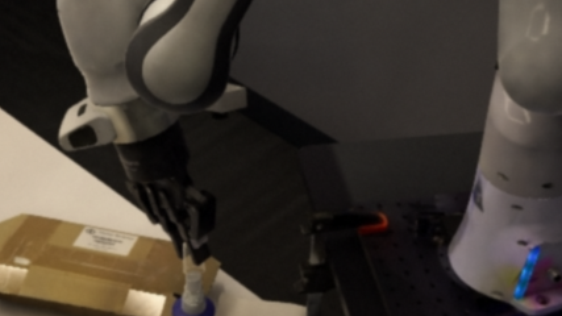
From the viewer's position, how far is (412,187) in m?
1.63

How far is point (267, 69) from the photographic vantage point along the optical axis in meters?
3.01

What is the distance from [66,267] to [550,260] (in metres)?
0.61

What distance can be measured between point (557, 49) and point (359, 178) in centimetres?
53.2

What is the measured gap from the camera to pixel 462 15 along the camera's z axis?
2.49 meters

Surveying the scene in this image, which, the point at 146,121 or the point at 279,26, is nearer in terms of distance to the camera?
the point at 146,121

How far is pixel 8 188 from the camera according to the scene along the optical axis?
1786mm

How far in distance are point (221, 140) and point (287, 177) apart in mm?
212

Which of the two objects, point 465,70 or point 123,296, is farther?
point 465,70

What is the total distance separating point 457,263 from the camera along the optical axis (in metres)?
1.43

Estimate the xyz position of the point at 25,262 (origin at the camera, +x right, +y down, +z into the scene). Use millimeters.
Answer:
(-331, 135, 1575)

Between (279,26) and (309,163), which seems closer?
(309,163)

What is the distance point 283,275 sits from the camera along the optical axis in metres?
2.70

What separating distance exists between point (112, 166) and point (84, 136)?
1.70 metres

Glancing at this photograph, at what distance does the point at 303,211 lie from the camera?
2.87m

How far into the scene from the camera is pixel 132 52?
3.725 ft

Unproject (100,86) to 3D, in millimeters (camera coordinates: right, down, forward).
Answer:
(-183, -73, 1241)
